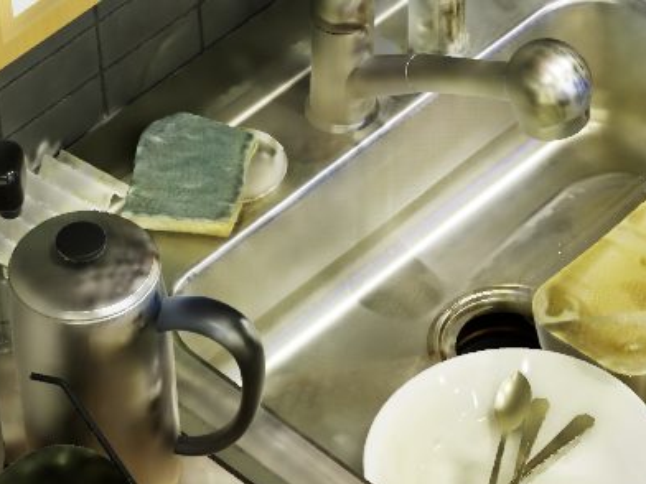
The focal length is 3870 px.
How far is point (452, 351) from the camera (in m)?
2.87
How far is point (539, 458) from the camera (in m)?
2.75
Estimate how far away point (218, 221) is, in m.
2.75
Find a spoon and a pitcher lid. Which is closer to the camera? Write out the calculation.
Spoon: at (516, 399), depth ≈ 279.2 cm
Pitcher lid: at (68, 280), depth ≈ 243.7 cm
Depths: 243.7 < 279.2
Closer to the camera: pitcher lid
